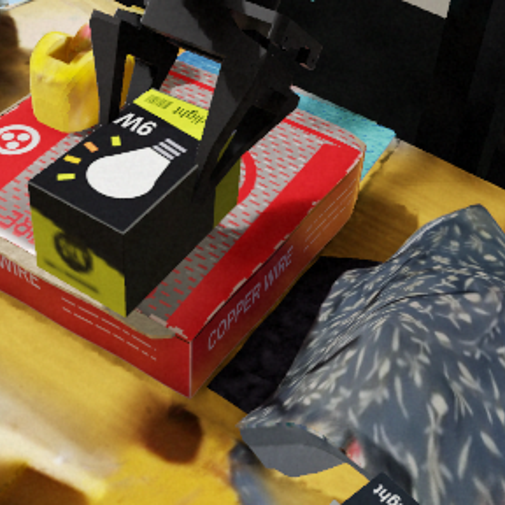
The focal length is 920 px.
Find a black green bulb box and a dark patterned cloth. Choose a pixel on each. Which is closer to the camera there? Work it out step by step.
Black green bulb box: at (130, 213), depth ≈ 43.1 cm
Dark patterned cloth: at (451, 349), depth ≈ 47.7 cm
Comparison: 43.1 < 47.7
Answer: black green bulb box
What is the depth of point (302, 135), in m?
0.630
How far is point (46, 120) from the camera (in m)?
0.619
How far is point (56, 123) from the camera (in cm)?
61.5
